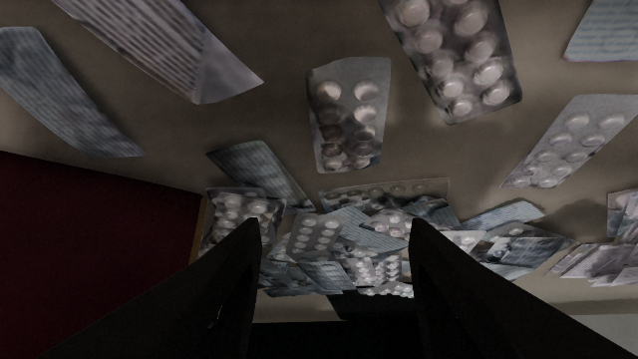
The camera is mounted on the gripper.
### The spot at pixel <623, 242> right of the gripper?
yes

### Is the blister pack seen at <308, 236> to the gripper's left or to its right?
left

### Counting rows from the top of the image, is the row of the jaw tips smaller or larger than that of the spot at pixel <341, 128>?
larger

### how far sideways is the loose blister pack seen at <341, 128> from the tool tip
right 3 millimetres

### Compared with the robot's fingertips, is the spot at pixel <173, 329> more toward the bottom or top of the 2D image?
bottom

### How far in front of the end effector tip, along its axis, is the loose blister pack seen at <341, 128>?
69 millimetres

